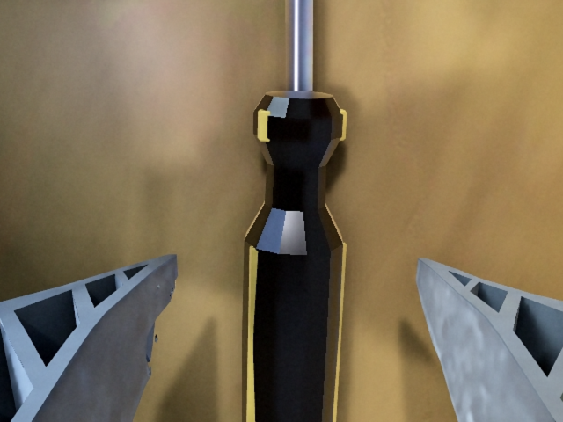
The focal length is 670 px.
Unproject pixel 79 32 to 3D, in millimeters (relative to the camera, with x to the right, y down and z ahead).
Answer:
(-43, -38, 145)

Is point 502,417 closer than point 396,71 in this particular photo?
Yes

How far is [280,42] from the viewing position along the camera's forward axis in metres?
0.14

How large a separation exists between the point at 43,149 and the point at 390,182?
3.08 inches

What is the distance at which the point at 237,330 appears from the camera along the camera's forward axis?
0.16 metres

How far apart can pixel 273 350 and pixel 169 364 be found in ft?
0.12

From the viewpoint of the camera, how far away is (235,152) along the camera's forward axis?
0.496 ft

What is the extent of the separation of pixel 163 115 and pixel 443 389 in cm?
9.5

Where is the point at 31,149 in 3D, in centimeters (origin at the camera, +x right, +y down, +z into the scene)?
(-5.6, -1.4, 15.2)

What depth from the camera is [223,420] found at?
171mm

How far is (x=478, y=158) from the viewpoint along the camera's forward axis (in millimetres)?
150

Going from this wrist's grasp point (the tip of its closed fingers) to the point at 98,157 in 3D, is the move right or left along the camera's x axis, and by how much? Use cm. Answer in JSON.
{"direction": "left", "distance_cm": 4.4}

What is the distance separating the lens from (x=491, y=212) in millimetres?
153

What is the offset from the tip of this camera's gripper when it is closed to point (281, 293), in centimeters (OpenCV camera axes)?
(-0.3, 0.6, 1.5)

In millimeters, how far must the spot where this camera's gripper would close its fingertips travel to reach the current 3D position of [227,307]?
45

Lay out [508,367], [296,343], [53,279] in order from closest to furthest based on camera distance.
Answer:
[508,367]
[296,343]
[53,279]

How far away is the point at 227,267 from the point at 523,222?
69 millimetres

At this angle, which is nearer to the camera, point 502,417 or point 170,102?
point 502,417

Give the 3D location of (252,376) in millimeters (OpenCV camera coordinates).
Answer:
(-6, 36, 146)

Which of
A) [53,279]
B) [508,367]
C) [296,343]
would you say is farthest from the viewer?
[53,279]

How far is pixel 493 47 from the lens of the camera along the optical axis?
0.14 metres

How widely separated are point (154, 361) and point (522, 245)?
0.09m

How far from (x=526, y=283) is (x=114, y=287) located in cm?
9.9

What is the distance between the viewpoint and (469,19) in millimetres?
141

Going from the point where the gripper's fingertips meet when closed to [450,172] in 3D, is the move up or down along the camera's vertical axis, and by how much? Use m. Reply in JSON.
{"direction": "up", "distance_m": 0.019}

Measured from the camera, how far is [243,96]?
14.7cm

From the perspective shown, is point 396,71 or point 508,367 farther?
point 396,71
